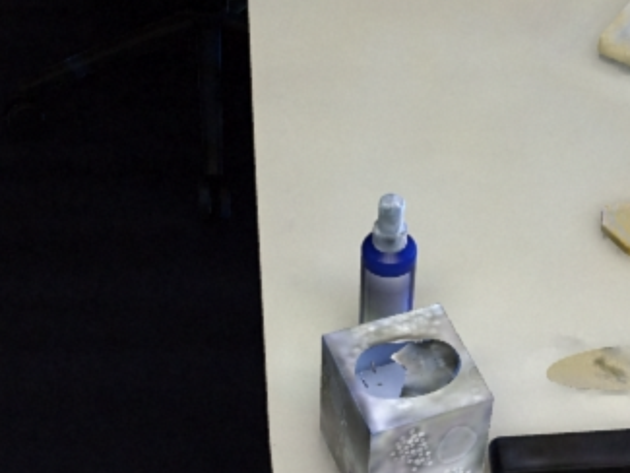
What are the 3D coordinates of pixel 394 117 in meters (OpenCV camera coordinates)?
(0.086, -0.128, 1.815)

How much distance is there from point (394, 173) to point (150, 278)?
0.994 meters

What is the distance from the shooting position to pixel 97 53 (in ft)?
9.423

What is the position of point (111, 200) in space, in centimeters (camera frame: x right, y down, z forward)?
(-33.2, -5.8, 280.1)

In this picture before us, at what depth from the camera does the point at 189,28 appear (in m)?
2.890

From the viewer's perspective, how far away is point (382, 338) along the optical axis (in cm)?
141.7

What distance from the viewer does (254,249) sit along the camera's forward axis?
2.724m

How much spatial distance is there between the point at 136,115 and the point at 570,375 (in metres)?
1.532

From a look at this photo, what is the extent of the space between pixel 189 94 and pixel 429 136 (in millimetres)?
1253

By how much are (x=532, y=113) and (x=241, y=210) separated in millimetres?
1032

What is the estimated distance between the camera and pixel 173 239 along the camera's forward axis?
2.739 m

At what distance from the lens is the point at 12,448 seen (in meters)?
2.438

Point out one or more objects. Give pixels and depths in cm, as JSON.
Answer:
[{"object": "blue spray bottle", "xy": [382, 264], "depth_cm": 147.1}, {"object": "tissue box", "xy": [392, 458], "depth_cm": 138.0}]

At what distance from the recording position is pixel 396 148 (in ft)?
5.842

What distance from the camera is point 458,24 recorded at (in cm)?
193.0
